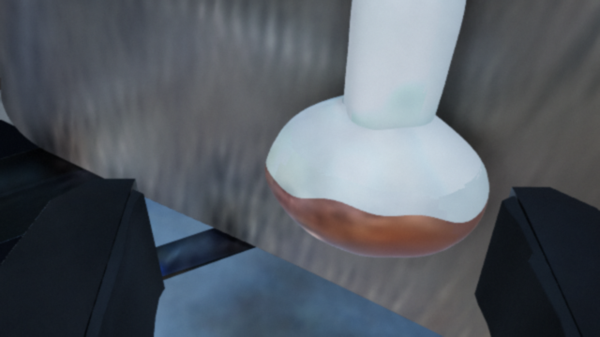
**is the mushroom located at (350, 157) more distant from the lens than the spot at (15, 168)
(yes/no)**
No

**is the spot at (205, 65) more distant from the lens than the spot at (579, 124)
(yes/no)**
Yes

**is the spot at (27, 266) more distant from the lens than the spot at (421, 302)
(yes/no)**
No

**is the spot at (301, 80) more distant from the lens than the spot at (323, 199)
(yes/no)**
Yes

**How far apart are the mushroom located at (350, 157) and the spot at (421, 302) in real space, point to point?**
97 millimetres

